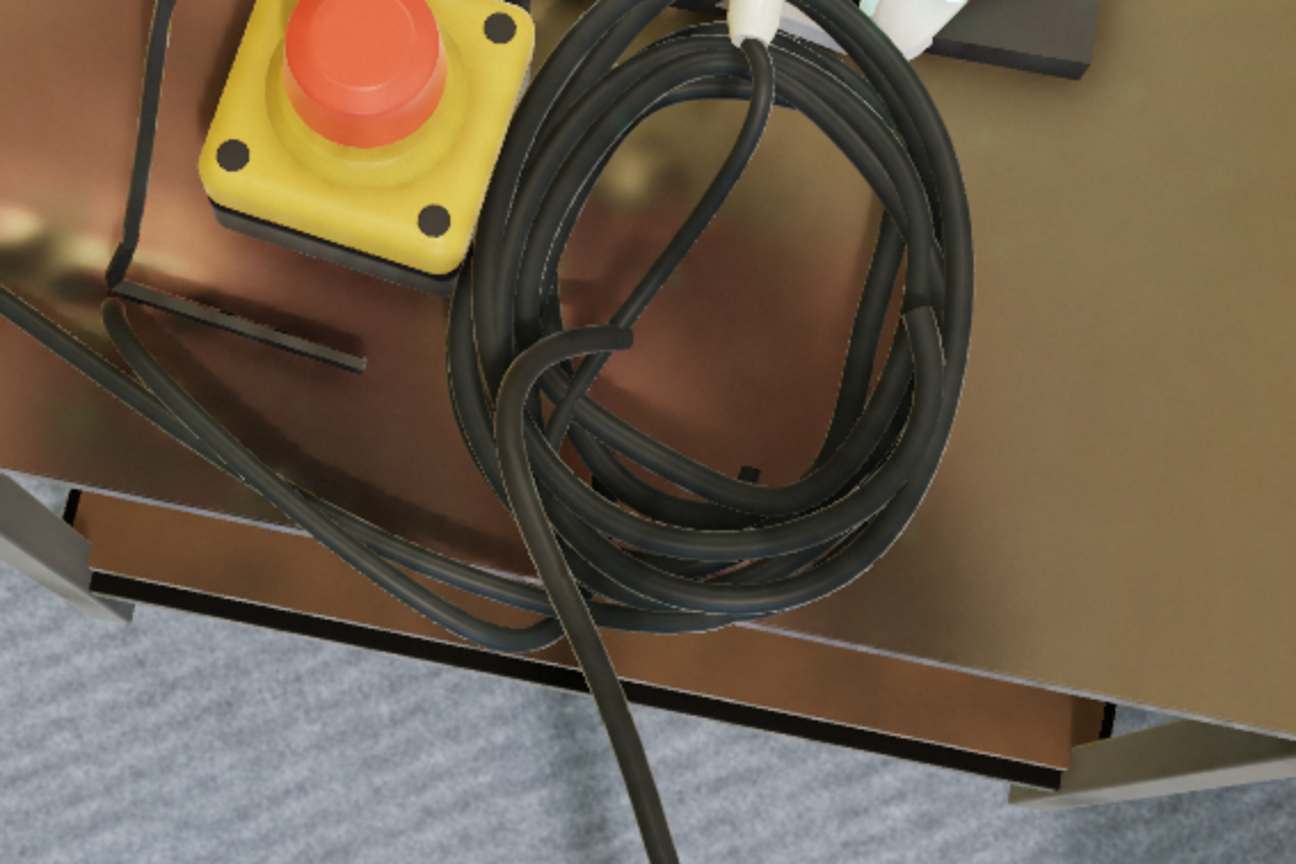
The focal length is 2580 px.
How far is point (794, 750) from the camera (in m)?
1.294
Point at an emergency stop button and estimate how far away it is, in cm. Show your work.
Pixel: (318, 156)
Opposite edges: (231, 70), (497, 159)
Size in the image = sqrt((497 - 231)^2 + (159 - 70)^2) = 280 px
True size ≈ 7.5 cm
Distance from the camera = focal length * true size / size in the image = 2580 * 7.5 / 280 = 69.1 cm
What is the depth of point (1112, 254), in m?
0.753
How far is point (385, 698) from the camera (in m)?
1.294
